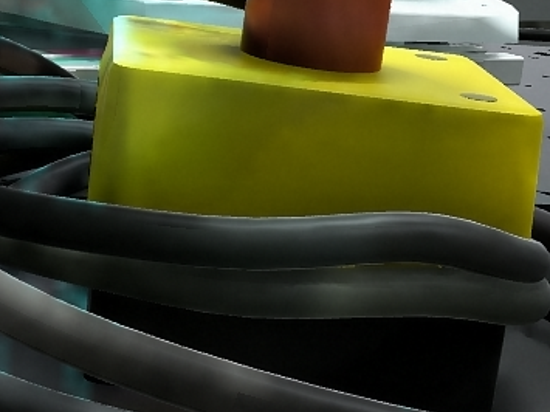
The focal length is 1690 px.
[INFO] distance camera to point x=423, y=98: 30.3 cm.
[INFO] line length point x=99, y=257 to point x=290, y=397: 6.2 cm.
[INFO] depth of point x=233, y=140: 29.9 cm.
[INFO] point x=290, y=397 vs point x=99, y=257 farther: Point x=99, y=257.
[INFO] point x=515, y=121 depth: 30.4 cm.
[INFO] point x=327, y=313 distance from lens: 27.6 cm.
[INFO] point x=369, y=189 camera distance: 30.3 cm.
